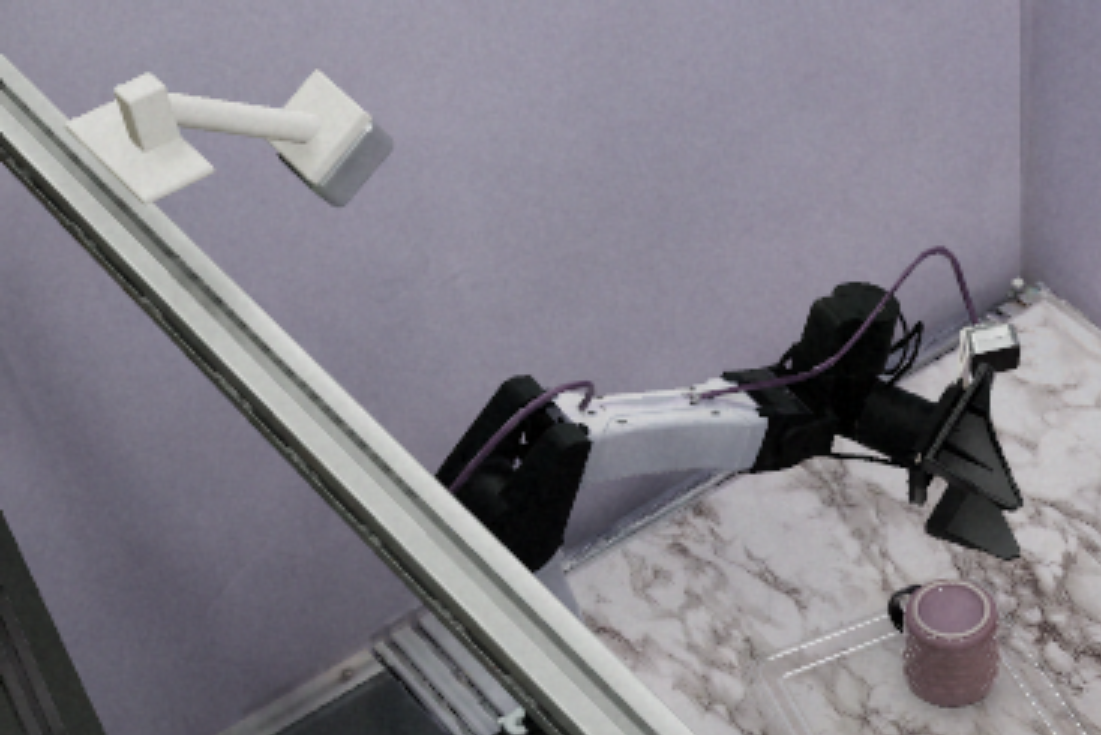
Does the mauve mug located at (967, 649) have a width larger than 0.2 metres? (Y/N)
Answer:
N
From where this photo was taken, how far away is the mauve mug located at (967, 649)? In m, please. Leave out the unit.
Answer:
1.86
